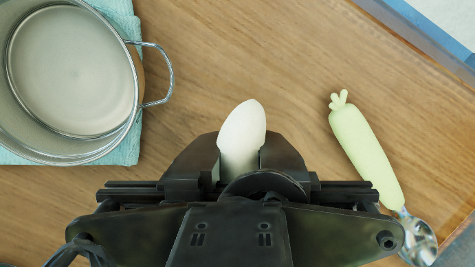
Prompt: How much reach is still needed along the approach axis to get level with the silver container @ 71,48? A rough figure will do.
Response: 5 cm

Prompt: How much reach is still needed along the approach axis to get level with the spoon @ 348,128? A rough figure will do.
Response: 5 cm

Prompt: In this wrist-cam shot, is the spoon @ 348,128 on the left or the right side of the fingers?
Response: right

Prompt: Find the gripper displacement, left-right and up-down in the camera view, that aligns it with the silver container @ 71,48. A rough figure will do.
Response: 11 cm left, then 5 cm up

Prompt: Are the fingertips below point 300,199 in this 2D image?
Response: no

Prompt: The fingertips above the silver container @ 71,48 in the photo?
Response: no

